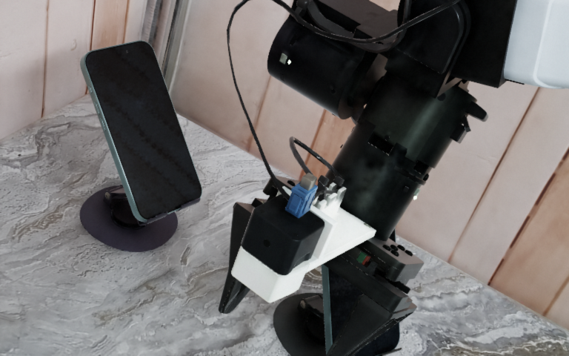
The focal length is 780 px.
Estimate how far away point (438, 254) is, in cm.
86.2
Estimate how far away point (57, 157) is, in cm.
74.1
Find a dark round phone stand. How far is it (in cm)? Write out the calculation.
Position in the image: (100, 214)
Edges: (85, 200), (167, 241)
Size in the image = sqrt((167 - 85)^2 + (241 - 200)^2) = 92 px
Real size ≈ 8.5 cm
Depth = focal length * real size / size in the image = 780 * 8.5 / 92 = 72.1 cm
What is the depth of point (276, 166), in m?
0.911
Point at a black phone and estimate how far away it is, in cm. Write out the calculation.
Position in the image: (154, 163)
Edges: (112, 46), (172, 212)
Size in the image = sqrt((172 - 112)^2 + (212 - 46)^2) = 177 px
Real size ≈ 14.7 cm
Depth = focal length * real size / size in the image = 780 * 14.7 / 177 = 64.8 cm
